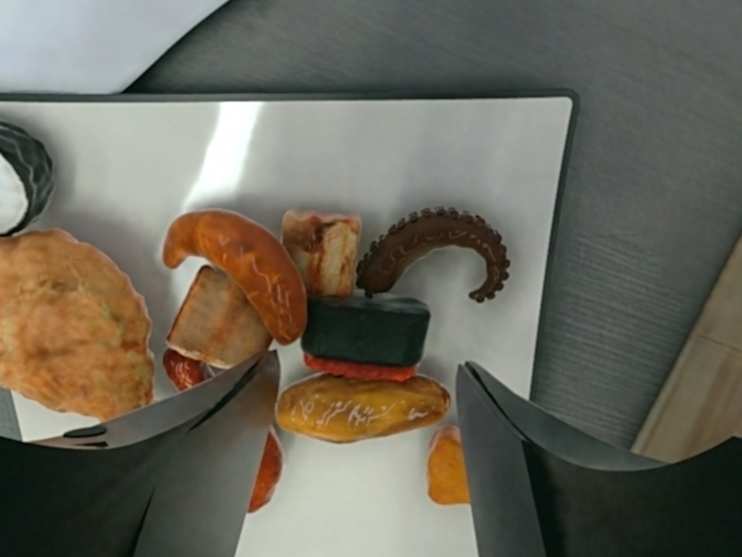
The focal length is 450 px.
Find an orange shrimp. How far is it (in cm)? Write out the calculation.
Pixel: (279, 277)
Opposite edges: (175, 219), (306, 310)
Apparent span = √((306 - 175)² + (310 - 219)²) = 160 px
Physical span ≈ 5.6 cm
Distance from the camera = focal length × physical span / apparent span = 450 × 5.6 / 160 = 15.8 cm
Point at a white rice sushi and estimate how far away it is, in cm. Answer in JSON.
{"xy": [8, 167], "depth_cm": 13.5}
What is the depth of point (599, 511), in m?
0.060
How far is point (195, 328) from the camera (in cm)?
16.0
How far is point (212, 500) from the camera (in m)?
0.098
